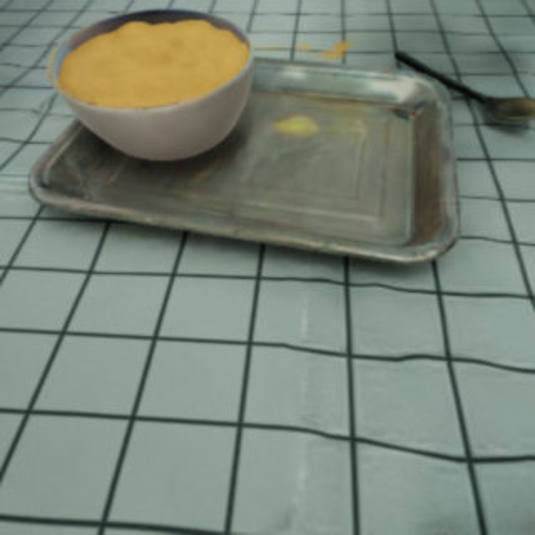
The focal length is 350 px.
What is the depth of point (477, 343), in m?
0.165
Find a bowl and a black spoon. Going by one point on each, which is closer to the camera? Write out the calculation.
Bowl: at (151, 99), depth ≈ 20.4 cm
Black spoon: at (530, 107), depth ≈ 25.1 cm
Compare the depths: 20.4 < 25.1
Closer: bowl
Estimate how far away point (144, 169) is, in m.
0.235
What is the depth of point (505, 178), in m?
0.225
